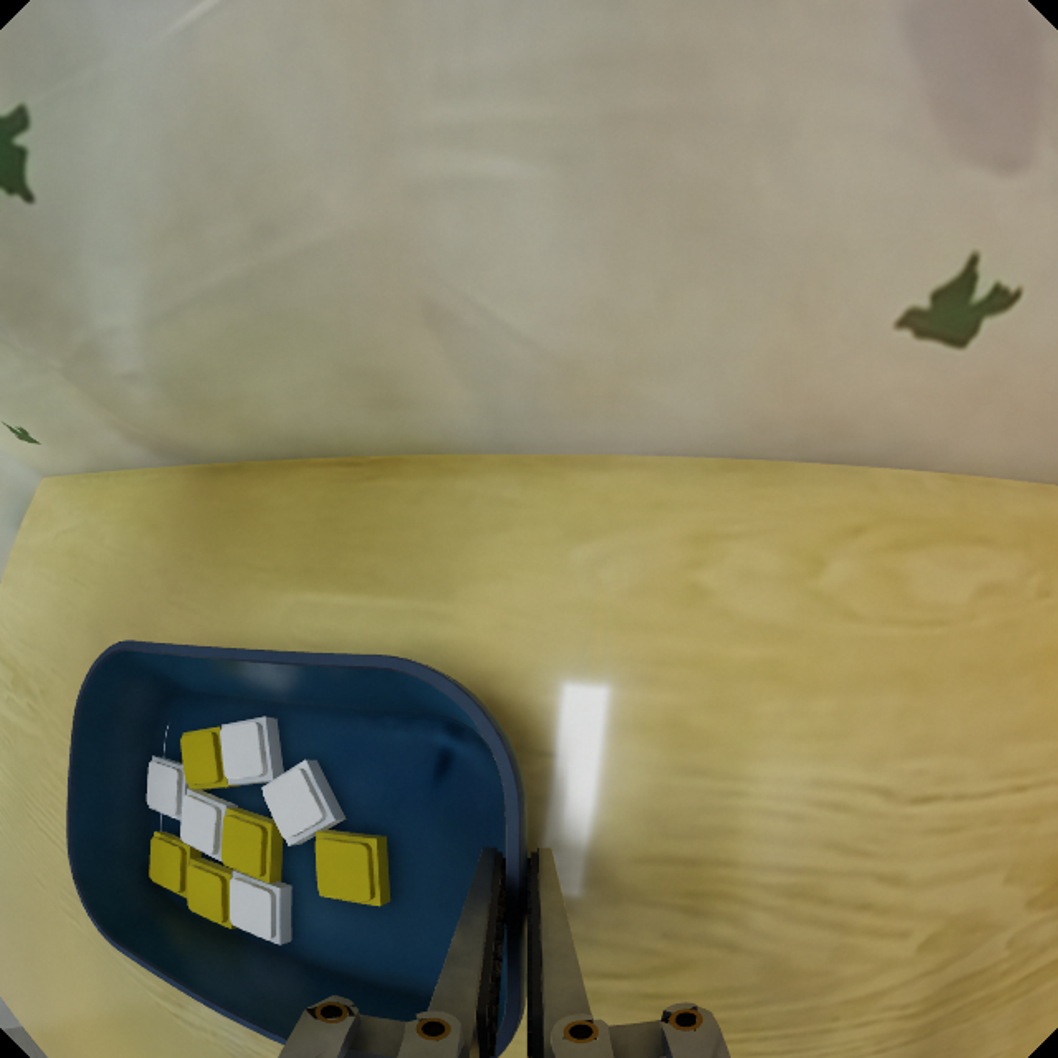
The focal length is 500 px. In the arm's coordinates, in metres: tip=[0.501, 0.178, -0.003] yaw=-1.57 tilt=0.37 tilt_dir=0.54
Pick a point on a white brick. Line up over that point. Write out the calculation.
White brick: pixel (164, 787)
Where the gripper would land: (542, 853)
Offset right in the image ≈ -0.200 m
Offset up in the image ≈ 0.003 m
Image right, in the arm's axes = (cos(yaw), sin(yaw)) = (cos(-1.57), sin(-1.57)) = (0.001, -1.000)
Image up, in the arm's axes = (-sin(yaw), cos(yaw)) = (1.000, 0.001)
Move = offset right × image right + offset up × image up = -0.200 × (0.001, -1.000) + 0.003 × (1.000, 0.001) = (0.003, 0.200) m
Target = tip + move = (0.501, 0.178) + (0.003, 0.200) = (0.504, 0.378) m
Length of the move = √(0.003² + 0.200²) = 0.200 m
Lined up before the move (within 0.02 m)? 0.200 ≥ 0.02, so no
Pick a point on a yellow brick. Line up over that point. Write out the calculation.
Yellow brick: pixel (200, 886)
Where the gripper would land: (542, 853)
Offset right in the image ≈ -0.168 m
Offset up in the image ≈ -0.045 m
Image right, in the arm's axes = (cos(yaw), sin(yaw)) = (cos(-1.57), sin(-1.57)) = (0.001, -1.000)
Image up, in the arm's axes = (-sin(yaw), cos(yaw)) = (1.000, 0.001)
Move = offset right × image right + offset up × image up = -0.168 × (0.001, -1.000) + (-0.045) × (1.000, 0.001) = (-0.045, 0.168) m
Target = tip + move = (0.501, 0.178) + (-0.045, 0.168) = (0.456, 0.346) m
Length of the move = √((-0.045)² + 0.168²) = 0.174 m
Lined up before the move (within 0.02 m)? 0.174 ≥ 0.02, so no
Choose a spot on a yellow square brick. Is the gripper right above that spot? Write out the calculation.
Yellow square brick: pixel (245, 838)
Where the gripper would land: (542, 853)
Offset right in the image ≈ -0.136 m
Offset up in the image ≈ -0.010 m (measured parallel to the ground, though from here the point appears above the landing spot)
Image right, in the arm's axes = (cos(yaw), sin(yaw)) = (cos(-1.57), sin(-1.57)) = (0.001, -1.000)
Image up, in the arm's axes = (-sin(yaw), cos(yaw)) = (1.000, 0.001)
Move = offset right × image right + offset up × image up = -0.136 × (0.001, -1.000) + (-0.010) × (1.000, 0.001) = (-0.010, 0.136) m
Target = tip + move = (0.501, 0.178) + (-0.010, 0.136) = (0.491, 0.314) m
Length of the move = √((-0.010)² + 0.136²) = 0.136 m
Lined up (within 0.02 m)? 0.136 ≥ 0.02, so no
